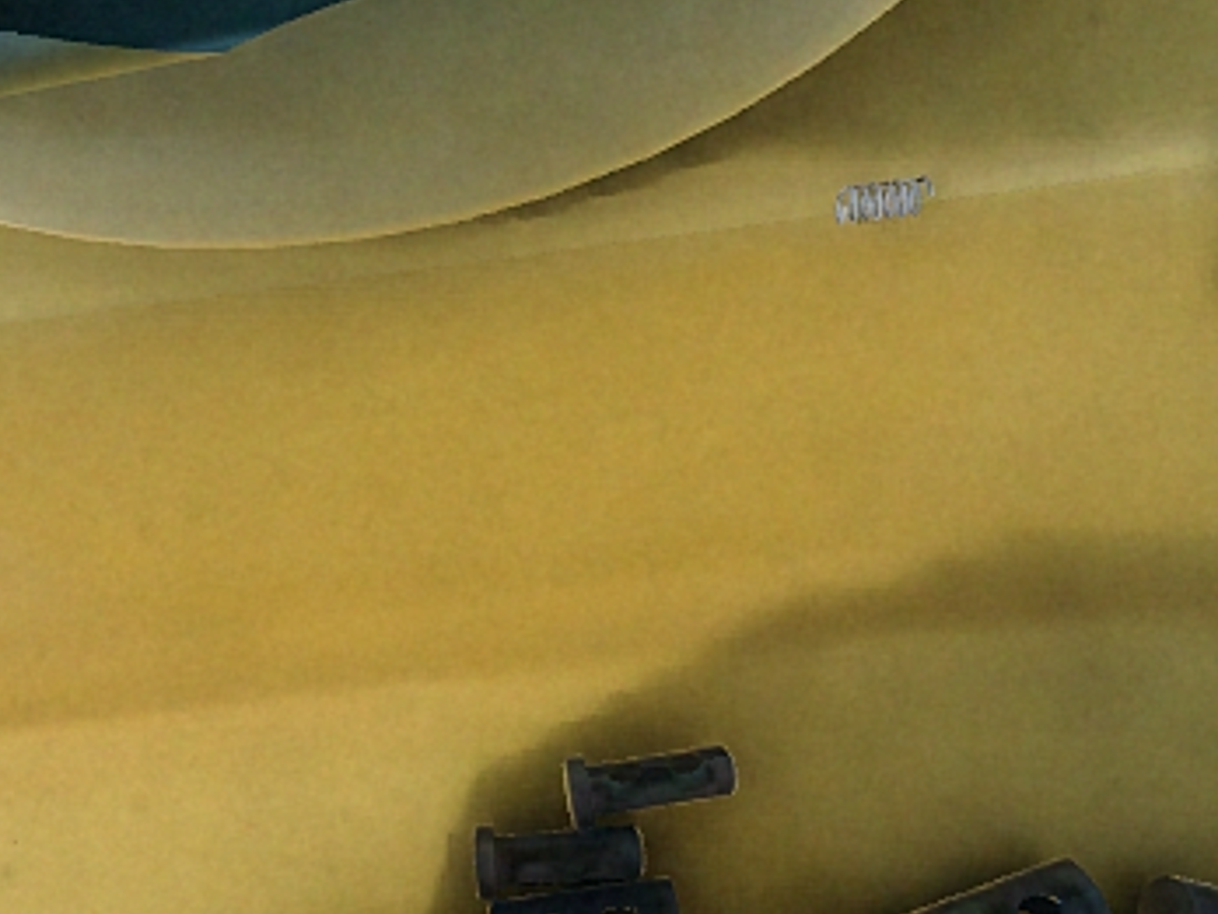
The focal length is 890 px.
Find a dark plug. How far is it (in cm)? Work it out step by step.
Pixel: (572, 863)
Opposite edges: (476, 861), (643, 861)
Apparent size = 643 - 476 = 167 px
Real size ~ 1.6 cm
Distance = focal length * real size / apparent size = 890 * 1.6 / 167 = 8.5 cm
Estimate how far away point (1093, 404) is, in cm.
9.7
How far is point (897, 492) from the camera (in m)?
0.096
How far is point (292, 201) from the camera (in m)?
0.076
